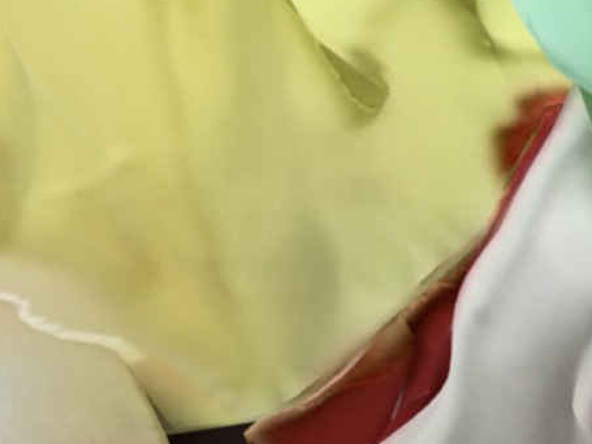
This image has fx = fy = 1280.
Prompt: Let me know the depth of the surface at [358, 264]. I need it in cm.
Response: about 24.1 centimetres

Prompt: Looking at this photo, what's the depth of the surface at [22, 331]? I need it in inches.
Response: about 9.9 inches

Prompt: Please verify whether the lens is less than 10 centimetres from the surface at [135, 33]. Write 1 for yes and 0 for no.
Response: 0

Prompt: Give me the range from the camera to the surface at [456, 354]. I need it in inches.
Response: about 8.6 inches

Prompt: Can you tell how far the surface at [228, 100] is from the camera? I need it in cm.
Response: about 23.4 centimetres

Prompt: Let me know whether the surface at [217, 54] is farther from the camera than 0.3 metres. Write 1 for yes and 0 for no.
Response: 0

